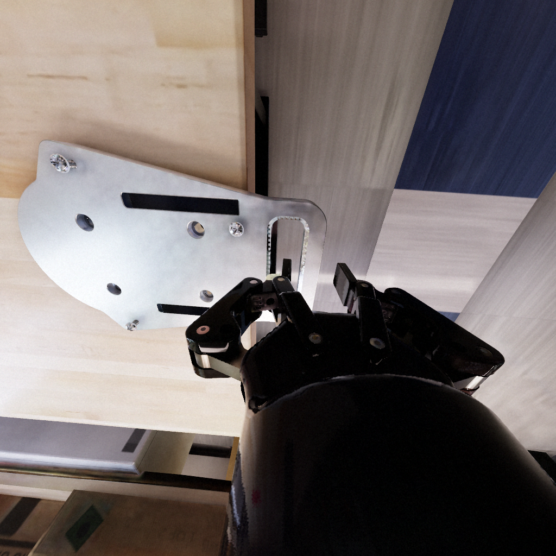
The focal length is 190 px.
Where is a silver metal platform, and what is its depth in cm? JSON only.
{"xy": [107, 227], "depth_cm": 16.5}
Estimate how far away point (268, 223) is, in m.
0.156
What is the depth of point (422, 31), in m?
0.589
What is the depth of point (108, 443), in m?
0.772
